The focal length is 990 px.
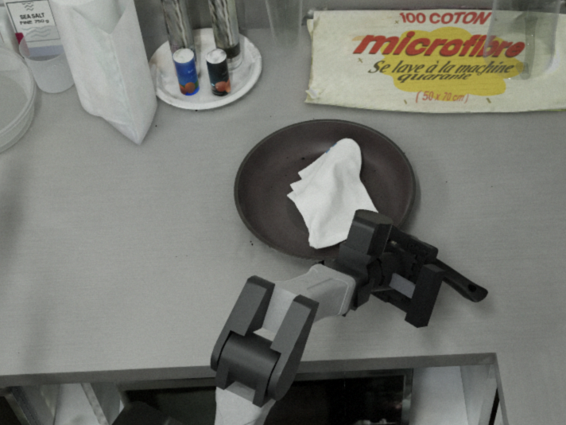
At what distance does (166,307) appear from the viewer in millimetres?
1657

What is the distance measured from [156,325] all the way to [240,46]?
65.9cm

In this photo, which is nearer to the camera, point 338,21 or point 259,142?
point 259,142

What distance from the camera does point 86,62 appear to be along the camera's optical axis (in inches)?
71.69

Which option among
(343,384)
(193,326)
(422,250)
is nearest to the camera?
(422,250)

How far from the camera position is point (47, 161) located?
6.150 ft

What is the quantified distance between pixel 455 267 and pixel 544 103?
0.413 m

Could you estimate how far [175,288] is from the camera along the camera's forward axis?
1679mm

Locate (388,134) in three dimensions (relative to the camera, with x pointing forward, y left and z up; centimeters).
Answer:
(186.1, -19.6, 14.4)

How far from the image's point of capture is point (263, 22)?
205.1cm

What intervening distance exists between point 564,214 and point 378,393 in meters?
0.448

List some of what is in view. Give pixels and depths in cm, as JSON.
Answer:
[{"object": "dark pepper can", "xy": [215, 74], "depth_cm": 190.0}, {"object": "printed towel", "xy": [391, 59], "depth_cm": 197.3}, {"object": "white cloth", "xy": [336, 205], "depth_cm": 171.3}]

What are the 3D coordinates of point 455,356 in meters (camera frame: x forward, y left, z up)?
(1.577, -0.272, -0.228)

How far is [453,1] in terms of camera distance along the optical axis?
6.632ft

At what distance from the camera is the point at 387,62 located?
196.7cm

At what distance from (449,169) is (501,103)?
18.6 cm

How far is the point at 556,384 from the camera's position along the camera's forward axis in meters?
1.528

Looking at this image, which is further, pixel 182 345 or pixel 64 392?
pixel 64 392
